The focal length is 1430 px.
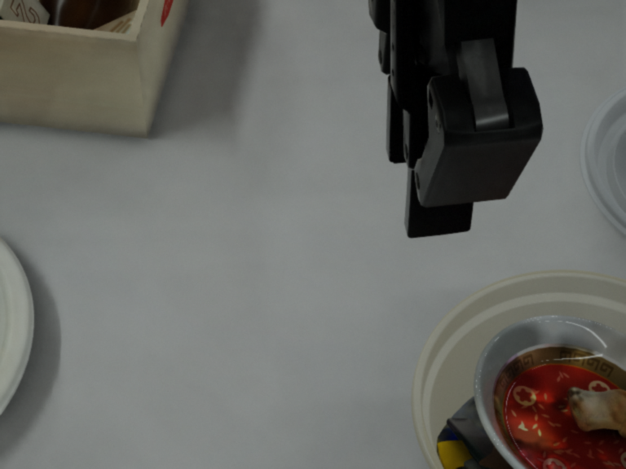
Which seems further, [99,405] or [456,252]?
[456,252]

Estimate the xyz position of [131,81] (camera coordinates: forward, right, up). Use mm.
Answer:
(628, -79, 67)

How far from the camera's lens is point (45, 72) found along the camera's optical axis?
2.070 feet

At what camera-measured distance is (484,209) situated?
63.3 cm

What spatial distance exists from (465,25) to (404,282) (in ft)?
0.779

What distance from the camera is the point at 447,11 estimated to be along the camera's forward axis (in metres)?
0.380

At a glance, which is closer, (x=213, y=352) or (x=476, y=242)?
(x=213, y=352)

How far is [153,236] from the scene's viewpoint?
62.1 centimetres

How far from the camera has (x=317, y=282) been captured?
0.607 m

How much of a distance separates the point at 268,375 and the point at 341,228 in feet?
0.271

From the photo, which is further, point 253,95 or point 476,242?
point 253,95

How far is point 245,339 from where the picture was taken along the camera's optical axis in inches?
23.14

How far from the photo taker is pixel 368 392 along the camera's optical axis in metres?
0.572

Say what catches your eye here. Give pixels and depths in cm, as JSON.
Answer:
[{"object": "tan toy dog", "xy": [597, 415], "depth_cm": 49.8}]

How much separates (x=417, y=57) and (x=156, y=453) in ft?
0.698

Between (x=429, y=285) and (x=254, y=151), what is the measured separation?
107mm

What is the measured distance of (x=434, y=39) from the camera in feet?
1.297

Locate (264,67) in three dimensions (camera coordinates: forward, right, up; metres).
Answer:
(0.686, -0.023, 0.080)
